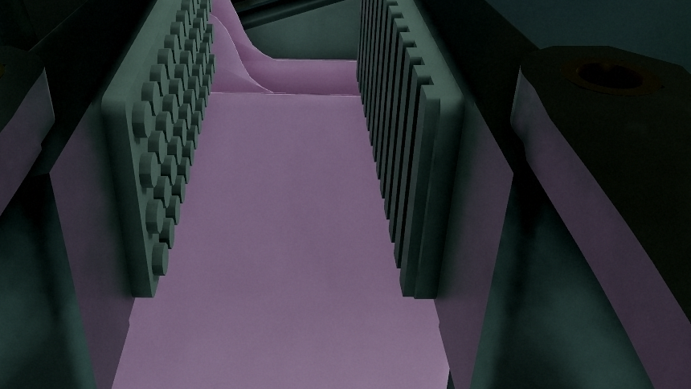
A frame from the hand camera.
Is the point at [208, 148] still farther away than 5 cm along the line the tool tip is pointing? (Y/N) N
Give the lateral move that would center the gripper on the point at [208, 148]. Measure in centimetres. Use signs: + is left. 1.7
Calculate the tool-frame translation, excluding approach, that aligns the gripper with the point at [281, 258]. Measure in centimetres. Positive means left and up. 0.1, -6.3
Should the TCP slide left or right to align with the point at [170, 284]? left
